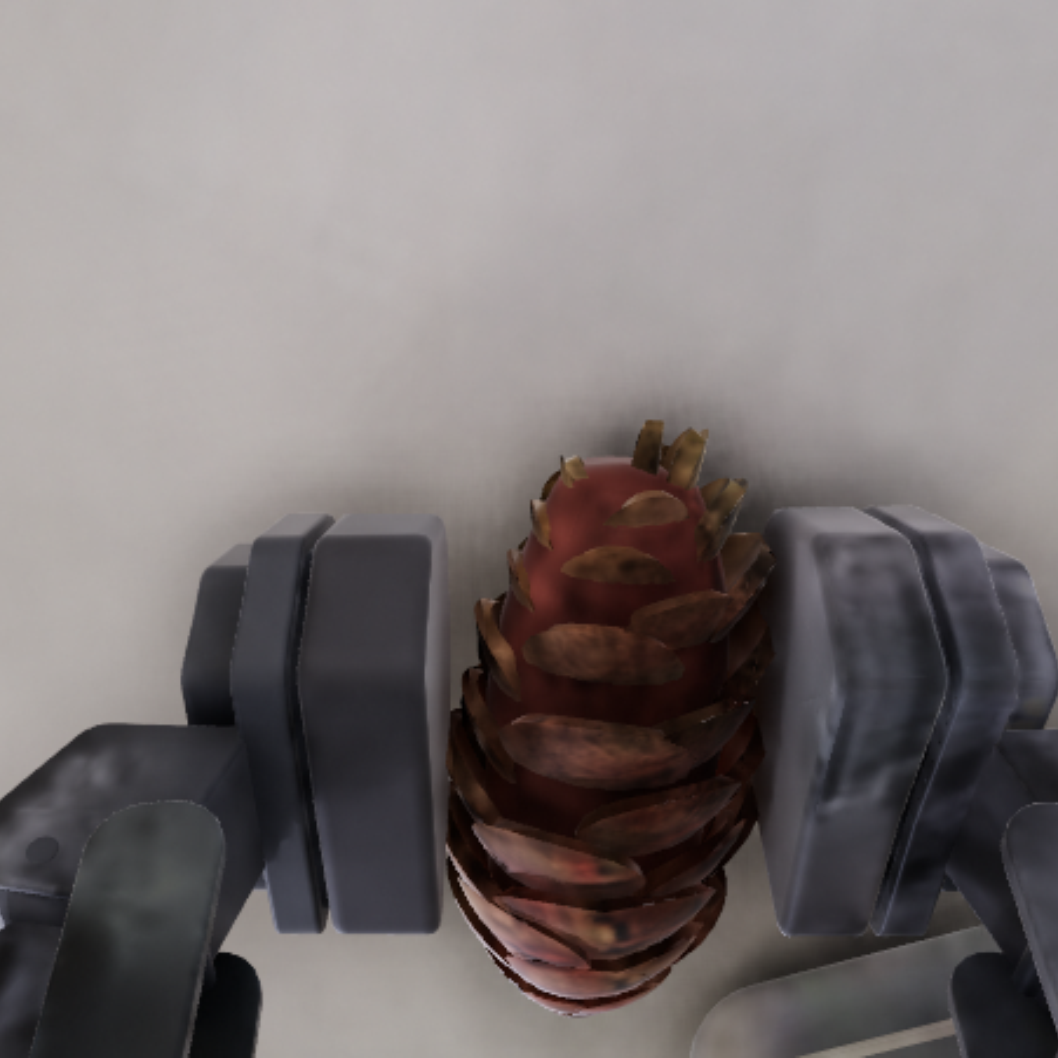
How far should the jaws open to grab the pine cone?
=> 31 millimetres
Find the distance between the pine cone and the camera.
=> 112 millimetres
What size is the pine cone along its longest edge?
=> 63 millimetres
